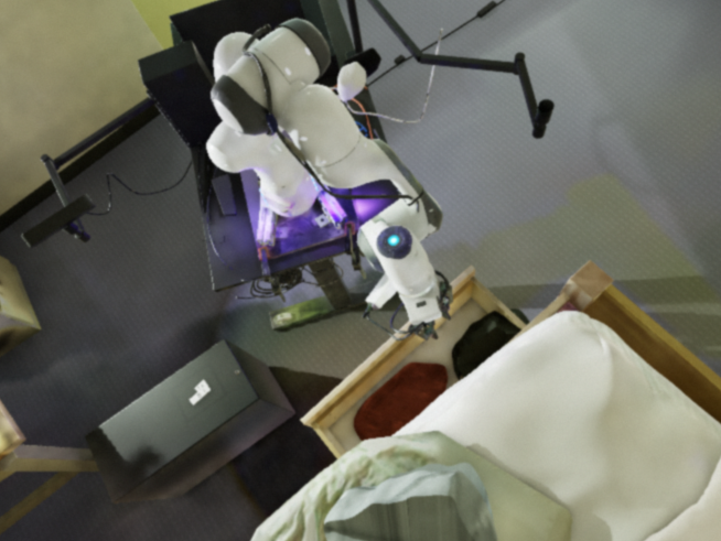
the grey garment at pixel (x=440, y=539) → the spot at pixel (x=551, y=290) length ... 1.59 metres.
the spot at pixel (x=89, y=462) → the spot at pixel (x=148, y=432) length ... 0.27 metres.
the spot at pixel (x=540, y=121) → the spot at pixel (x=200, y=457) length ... 1.48 metres.
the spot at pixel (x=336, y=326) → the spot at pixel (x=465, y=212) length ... 0.74 metres.
